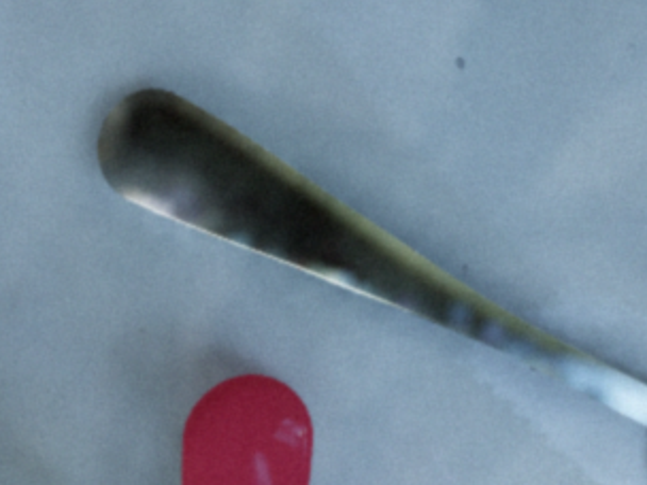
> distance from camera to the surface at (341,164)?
about 8.7 centimeters
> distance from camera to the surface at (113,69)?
about 7.7 centimeters
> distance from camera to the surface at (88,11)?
about 7.4 centimeters
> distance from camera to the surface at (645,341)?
about 10.6 centimeters
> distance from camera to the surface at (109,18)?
about 7.5 centimeters
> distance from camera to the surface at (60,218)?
about 7.9 centimeters
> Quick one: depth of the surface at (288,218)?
about 8.1 centimeters
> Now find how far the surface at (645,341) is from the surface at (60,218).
about 10.2 centimeters
